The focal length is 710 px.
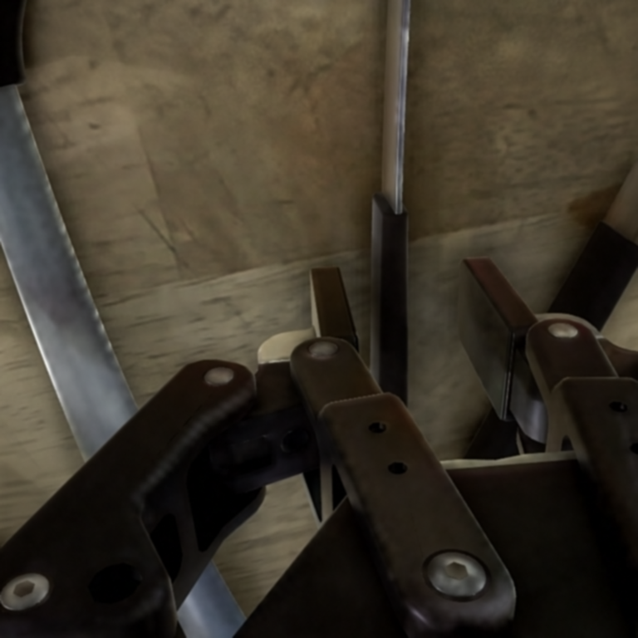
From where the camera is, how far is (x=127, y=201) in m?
0.16

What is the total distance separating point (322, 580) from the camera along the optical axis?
0.267 ft

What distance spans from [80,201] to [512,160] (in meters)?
0.10

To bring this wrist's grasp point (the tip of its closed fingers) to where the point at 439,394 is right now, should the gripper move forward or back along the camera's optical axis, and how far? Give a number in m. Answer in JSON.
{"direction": "forward", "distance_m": 0.023}

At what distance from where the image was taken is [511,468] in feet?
0.32

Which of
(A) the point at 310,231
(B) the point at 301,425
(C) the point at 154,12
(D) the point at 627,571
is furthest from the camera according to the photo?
(A) the point at 310,231

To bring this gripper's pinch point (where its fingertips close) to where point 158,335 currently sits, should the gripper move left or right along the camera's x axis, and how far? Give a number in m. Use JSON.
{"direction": "left", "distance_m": 0.059}

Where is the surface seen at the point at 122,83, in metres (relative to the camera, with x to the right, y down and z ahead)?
(-0.042, -0.050, 0.152)

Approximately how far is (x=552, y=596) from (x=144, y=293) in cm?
12.4

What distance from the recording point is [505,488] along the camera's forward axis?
0.09m

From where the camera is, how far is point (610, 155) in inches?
6.65

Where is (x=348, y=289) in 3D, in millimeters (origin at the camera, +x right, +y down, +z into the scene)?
(7, -7, 178)

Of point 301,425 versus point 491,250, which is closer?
point 301,425

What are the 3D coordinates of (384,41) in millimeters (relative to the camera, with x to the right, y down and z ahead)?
(14, -60, 153)

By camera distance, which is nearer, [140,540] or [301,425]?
[140,540]

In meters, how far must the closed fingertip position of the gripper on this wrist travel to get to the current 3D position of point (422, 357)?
0.02

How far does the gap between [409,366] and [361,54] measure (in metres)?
0.08

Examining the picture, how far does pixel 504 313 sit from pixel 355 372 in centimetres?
3.9

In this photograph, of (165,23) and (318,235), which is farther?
(318,235)

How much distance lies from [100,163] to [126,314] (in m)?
0.04

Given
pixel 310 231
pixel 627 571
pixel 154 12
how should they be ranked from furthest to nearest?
pixel 310 231, pixel 154 12, pixel 627 571

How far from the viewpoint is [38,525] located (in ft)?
0.29

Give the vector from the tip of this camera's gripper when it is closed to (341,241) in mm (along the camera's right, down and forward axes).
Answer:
(-13, -15, 1)

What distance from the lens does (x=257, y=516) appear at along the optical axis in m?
0.21

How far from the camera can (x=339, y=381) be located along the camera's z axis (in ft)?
0.38

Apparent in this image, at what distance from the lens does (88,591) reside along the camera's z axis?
0.08 meters

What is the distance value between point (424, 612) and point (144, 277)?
122mm
